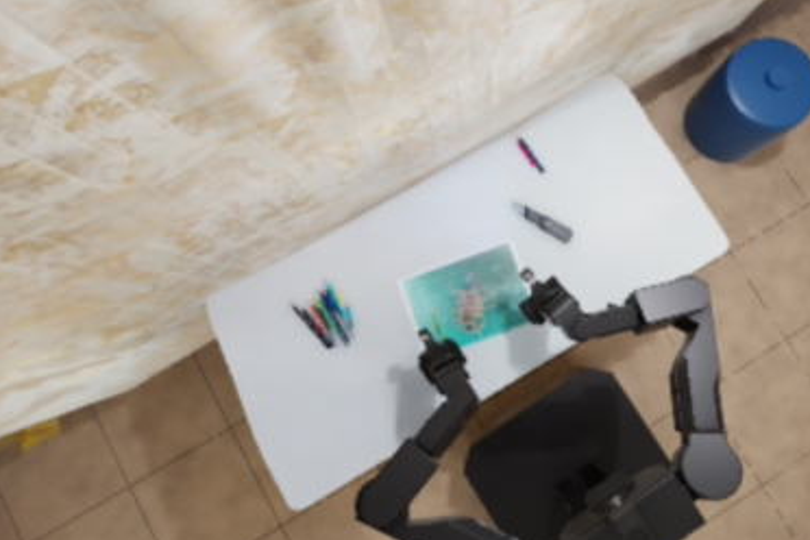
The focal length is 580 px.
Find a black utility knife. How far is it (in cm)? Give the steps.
Pixel: (549, 225)
Edge pixels: (511, 205), (570, 237)
Apparent size = √((570 − 511)² + (237 − 205)²) = 67 px
Actual size ≈ 17.8 cm
Depth = focal length × actual size / apparent size = 580 × 17.8 / 67 = 154.1 cm
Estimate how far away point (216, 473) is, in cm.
212.3
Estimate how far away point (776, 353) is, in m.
2.279
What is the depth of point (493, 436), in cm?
195.3
